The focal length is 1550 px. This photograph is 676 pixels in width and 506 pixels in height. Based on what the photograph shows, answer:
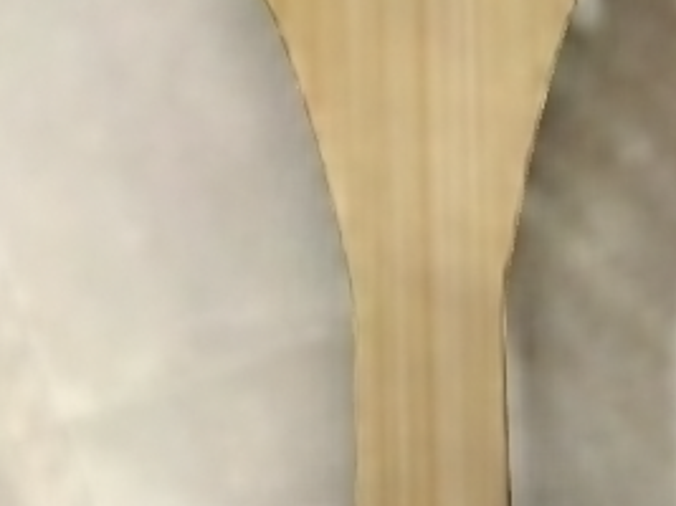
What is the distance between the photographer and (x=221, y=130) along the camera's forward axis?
237 millimetres

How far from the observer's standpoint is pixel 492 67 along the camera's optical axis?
0.200 m

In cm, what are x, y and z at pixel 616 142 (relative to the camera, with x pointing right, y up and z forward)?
(4.2, 1.7, 23.2)

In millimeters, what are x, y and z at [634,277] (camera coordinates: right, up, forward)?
(45, -4, 232)

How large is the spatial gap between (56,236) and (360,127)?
0.061m

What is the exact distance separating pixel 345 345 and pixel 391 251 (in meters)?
0.038

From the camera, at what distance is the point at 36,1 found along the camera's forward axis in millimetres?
240

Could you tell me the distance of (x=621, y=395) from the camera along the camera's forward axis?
232 millimetres

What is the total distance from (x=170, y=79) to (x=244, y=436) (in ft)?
0.182

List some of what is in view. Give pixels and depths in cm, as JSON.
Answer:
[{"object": "wooden utensil", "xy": [419, 29], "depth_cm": 20.1}]

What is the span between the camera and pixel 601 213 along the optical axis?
0.762 ft

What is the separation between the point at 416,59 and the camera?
0.660 ft

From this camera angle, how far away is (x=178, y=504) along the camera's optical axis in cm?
23.9

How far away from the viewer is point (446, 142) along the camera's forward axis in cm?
20.1
